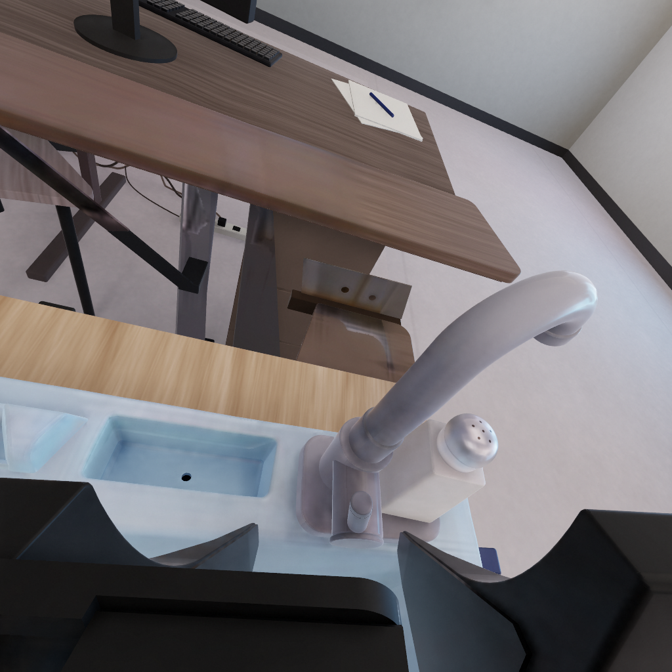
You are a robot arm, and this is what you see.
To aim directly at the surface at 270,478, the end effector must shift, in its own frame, down.
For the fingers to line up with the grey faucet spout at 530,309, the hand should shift 2.5 inches right.
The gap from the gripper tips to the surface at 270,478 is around 2.9 inches.
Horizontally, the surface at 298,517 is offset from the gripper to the left.
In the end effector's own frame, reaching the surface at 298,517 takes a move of 0.7 inches left, 1.4 inches down and 1.5 inches forward.
